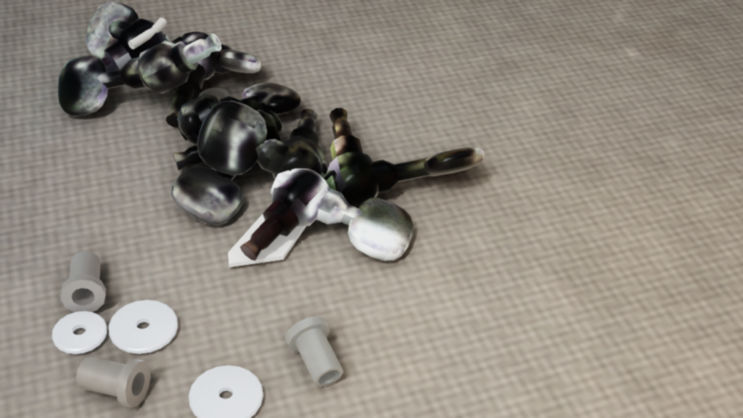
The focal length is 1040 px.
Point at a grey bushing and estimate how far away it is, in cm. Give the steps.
Location: (120, 380)
Opposite edges: (76, 371), (148, 386)
Span in the image = √((148 − 76)² + (386 − 371)²) = 74 px
Actual span ≈ 1.8 cm
Distance = focal length × actual span ÷ span in the image = 1040 × 1.8 ÷ 74 = 25.3 cm
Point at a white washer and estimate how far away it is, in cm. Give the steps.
Location: (234, 377)
Opposite edges: (189, 391), (262, 391)
Span in the image = 262 − 189 = 73 px
Actual span ≈ 1.8 cm
Distance = focal length × actual span ÷ span in the image = 1040 × 1.8 ÷ 73 = 25.6 cm
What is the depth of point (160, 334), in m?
0.27
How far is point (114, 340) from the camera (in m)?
0.27
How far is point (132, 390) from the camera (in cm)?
25.8
